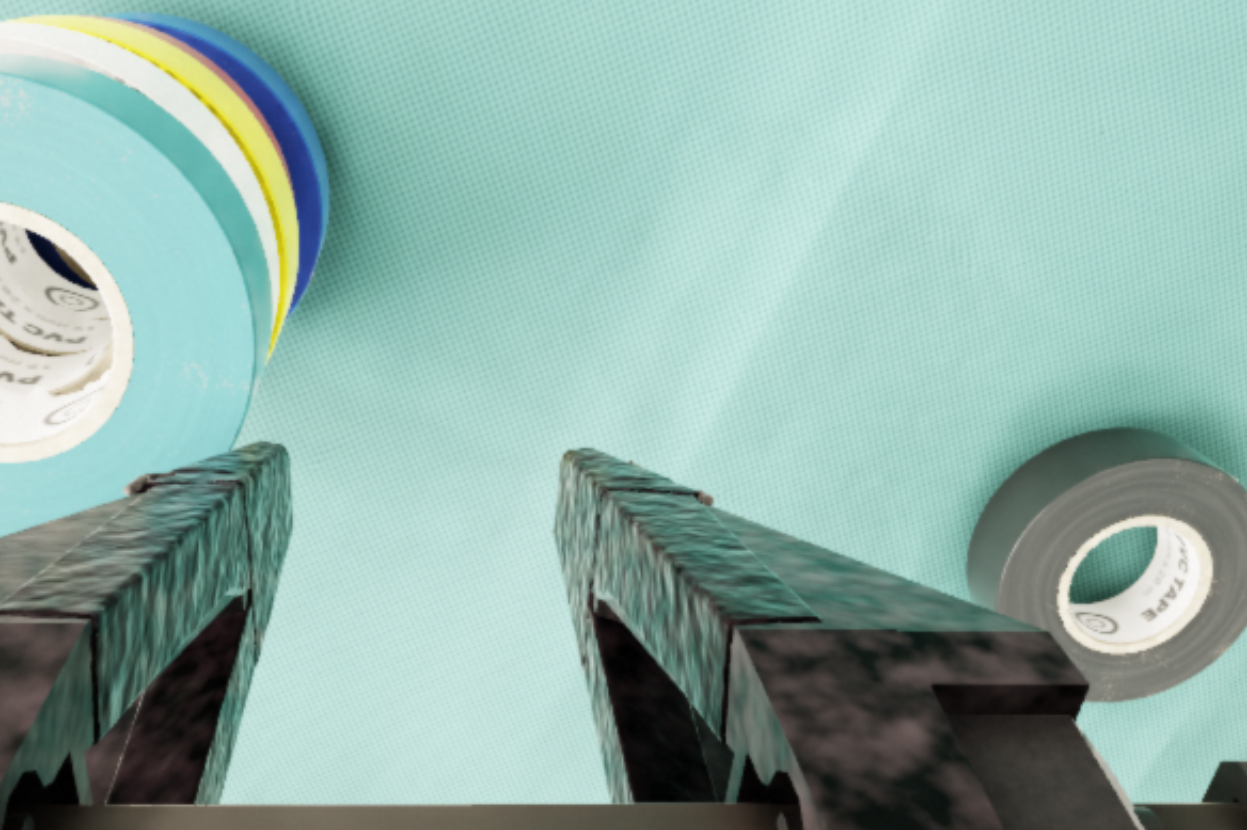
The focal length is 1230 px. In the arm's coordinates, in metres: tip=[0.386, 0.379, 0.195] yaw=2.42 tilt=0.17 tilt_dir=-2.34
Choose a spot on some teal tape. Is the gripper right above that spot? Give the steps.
Teal tape: at (97, 165)
Where the gripper would land: (427, 260)
Error right in the picture ≈ -0.043 m
Error up in the picture ≈ 0.038 m
Picture right, in the arm's axes = (cos(yaw), sin(yaw)) = (cos(2.42), sin(2.42)) = (-0.751, 0.661)
Picture up, in the arm's axes = (-sin(yaw), cos(yaw)) = (-0.661, -0.751)
Move = error right × picture right + error up × picture up = -0.043 × (-0.751, 0.661) + 0.038 × (-0.661, -0.751) = (0.007, -0.057) m
Goal = tip + move = (0.386, 0.379) + (0.007, -0.057) = (0.393, 0.322) m
Length of the move = √(0.007² + (-0.057)²) = 0.057 m
Lined up (within 0.02 m)? 0.057 ≥ 0.02, so no
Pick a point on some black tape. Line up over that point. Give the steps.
Black tape: at (1079, 493)
Where the gripper would land: (427, 260)
Error right in the picture ≈ 0.150 m
Error up in the picture ≈ -0.046 m
Picture right, in the arm's axes = (cos(yaw), sin(yaw)) = (cos(2.42), sin(2.42)) = (-0.751, 0.661)
Picture up, in the arm's axes = (-sin(yaw), cos(yaw)) = (-0.661, -0.751)
Move = error right × picture right + error up × picture up = 0.150 × (-0.751, 0.661) + (-0.046) × (-0.661, -0.751) = (-0.082, 0.134) m
Goal = tip + move = (0.386, 0.379) + (-0.082, 0.134) = (0.304, 0.513) m
Length of the move = √((-0.082)² + 0.134²) = 0.157 m
Lined up already (within 0.02 m)? 0.157 ≥ 0.02, so no
